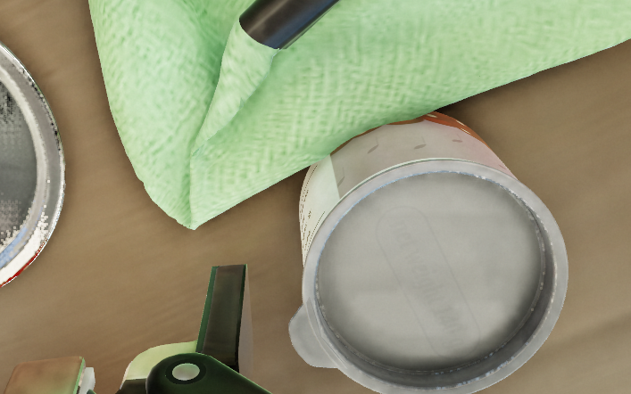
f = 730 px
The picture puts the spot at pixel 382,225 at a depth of 181 mm.
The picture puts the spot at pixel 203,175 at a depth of 215 mm.
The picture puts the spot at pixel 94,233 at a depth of 231 mm.
